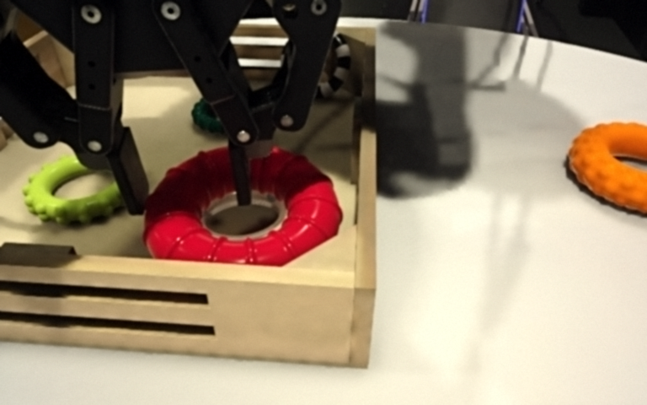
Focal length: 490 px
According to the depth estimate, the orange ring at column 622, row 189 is 29.0 cm from the camera.
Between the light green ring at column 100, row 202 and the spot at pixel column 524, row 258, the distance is 24.1 cm.
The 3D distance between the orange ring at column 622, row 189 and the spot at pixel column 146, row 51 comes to 27.3 cm.
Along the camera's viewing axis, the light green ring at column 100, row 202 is 28.0 cm out.
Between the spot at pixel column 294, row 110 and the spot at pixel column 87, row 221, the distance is 16.0 cm.
